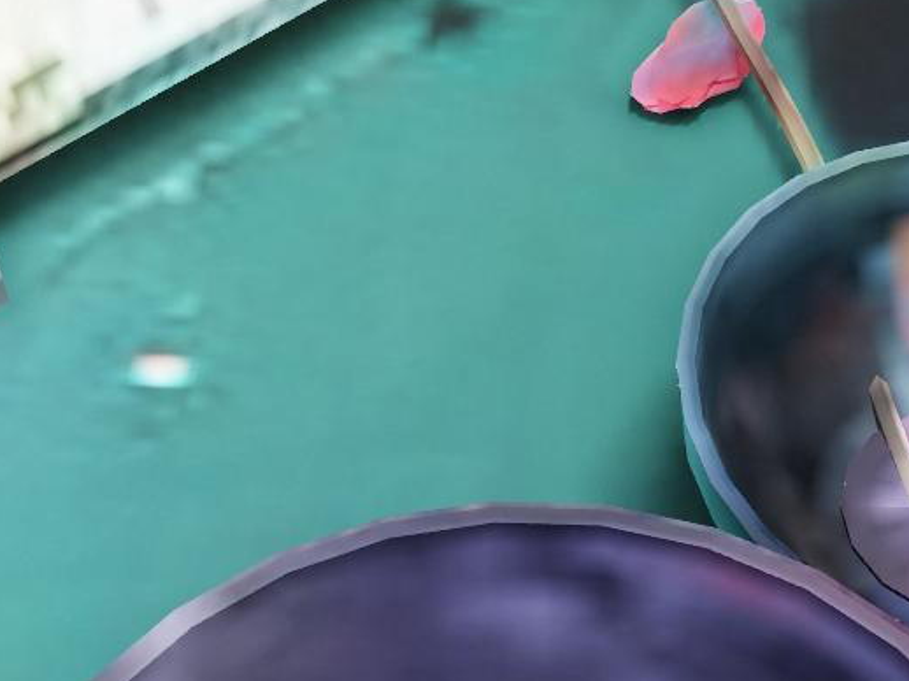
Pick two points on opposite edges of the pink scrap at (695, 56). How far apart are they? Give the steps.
Actual span ≈ 1.9 cm
Edge pixels: (630, 93), (731, 36)
Apparent span = √((731 − 630)² + (93 − 36)²) = 116 px
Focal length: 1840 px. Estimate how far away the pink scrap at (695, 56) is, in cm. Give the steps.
Distance = focal length × actual span ÷ apparent span = 1840 × 1.9 ÷ 116 = 30.1 cm
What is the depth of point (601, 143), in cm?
27.8
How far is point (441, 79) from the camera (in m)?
0.285
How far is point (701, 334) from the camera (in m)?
0.217
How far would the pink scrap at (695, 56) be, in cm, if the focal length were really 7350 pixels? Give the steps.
Distance = focal length × actual span ÷ apparent span = 7350 × 1.9 ÷ 116 = 120.4 cm
